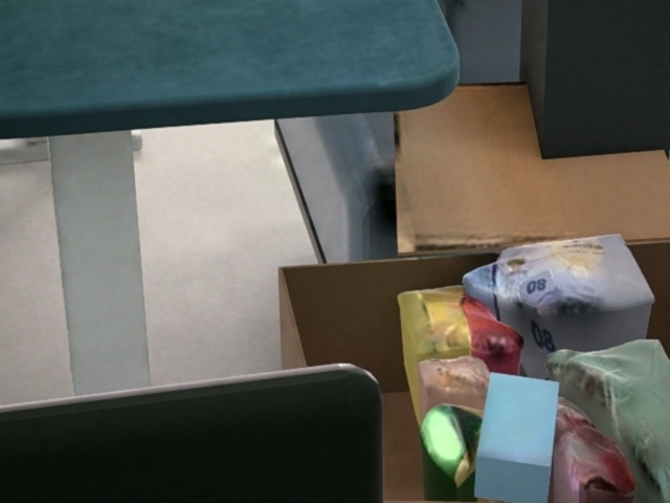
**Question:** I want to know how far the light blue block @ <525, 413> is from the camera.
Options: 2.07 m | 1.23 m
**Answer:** 2.07 m

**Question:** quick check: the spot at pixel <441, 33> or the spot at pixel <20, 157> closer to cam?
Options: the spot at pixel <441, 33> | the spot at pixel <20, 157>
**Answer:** the spot at pixel <441, 33>

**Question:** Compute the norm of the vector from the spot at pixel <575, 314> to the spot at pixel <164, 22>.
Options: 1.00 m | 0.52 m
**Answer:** 0.52 m

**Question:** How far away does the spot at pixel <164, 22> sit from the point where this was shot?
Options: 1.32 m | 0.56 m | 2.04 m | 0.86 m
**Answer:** 2.04 m

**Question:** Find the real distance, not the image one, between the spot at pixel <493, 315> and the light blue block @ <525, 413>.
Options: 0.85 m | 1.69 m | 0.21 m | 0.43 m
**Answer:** 0.21 m

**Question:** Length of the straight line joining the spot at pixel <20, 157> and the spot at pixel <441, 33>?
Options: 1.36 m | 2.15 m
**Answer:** 1.36 m

